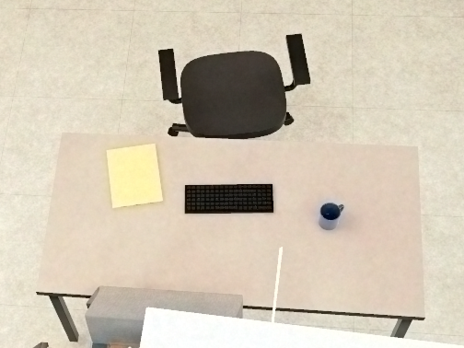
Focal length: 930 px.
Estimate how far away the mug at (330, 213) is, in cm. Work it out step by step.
Physical span ≈ 11.1 cm
Opposite edges: (328, 230), (333, 202)
Span in the image = √((333 - 328)² + (230 - 202)²) = 28 px
Depth = focal length · physical span / span in the image = 930 · 11.1 / 28 = 368.7 cm
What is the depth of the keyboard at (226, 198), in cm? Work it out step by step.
Physical span ≈ 35.8 cm
Opposite edges: (185, 198), (273, 198)
Span in the image = 273 - 185 = 88 px
Depth = focal length · physical span / span in the image = 930 · 35.8 / 88 = 378.3 cm
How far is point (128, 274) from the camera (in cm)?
370.1
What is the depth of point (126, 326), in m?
3.64
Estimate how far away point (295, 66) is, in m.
4.10
